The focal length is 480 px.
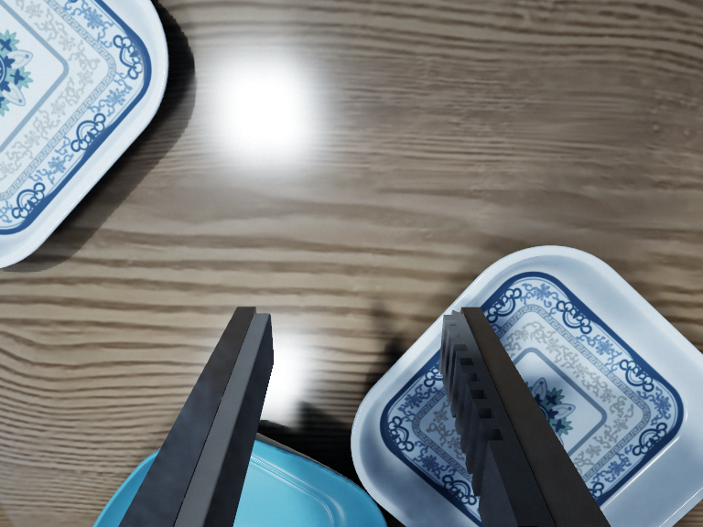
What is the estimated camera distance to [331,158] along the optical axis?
8.96 inches

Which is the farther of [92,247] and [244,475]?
[92,247]

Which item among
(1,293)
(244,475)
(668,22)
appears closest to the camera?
(244,475)

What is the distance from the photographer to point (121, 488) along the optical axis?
0.222m

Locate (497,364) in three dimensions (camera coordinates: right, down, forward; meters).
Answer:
(0.023, 0.016, 0.075)

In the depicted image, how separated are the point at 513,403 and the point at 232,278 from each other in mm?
188

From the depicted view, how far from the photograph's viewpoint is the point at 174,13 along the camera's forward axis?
219 millimetres

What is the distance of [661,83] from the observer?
0.727 ft

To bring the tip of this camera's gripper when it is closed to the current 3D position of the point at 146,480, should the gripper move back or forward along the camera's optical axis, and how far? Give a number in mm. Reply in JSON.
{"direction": "back", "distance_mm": 39}

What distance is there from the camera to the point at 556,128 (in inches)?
8.85

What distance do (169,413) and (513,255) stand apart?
18.5 centimetres

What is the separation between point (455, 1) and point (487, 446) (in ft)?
0.696

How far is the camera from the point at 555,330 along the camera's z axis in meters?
0.233

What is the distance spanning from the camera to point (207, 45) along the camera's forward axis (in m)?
0.221

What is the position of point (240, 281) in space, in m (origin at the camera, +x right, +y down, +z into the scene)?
(-0.054, 0.009, 0.237)

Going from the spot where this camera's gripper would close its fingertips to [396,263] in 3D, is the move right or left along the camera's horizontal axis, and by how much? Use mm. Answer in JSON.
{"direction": "right", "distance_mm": 21}

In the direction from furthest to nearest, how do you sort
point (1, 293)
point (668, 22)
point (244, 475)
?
1. point (1, 293)
2. point (668, 22)
3. point (244, 475)

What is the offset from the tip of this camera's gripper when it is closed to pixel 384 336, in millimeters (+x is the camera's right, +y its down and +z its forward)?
(15, 22, 146)

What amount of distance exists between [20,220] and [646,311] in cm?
28.8

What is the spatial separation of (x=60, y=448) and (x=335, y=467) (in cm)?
14.2

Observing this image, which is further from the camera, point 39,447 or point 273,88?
point 39,447

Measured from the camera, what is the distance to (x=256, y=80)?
22.3 cm

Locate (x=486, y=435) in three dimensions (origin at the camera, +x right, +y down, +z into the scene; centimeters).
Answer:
(1.7, 2.2, 6.3)

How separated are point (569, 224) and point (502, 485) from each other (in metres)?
0.201

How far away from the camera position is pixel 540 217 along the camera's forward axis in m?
0.231

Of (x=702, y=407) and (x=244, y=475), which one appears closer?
(x=244, y=475)

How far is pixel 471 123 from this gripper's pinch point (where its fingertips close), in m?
0.162
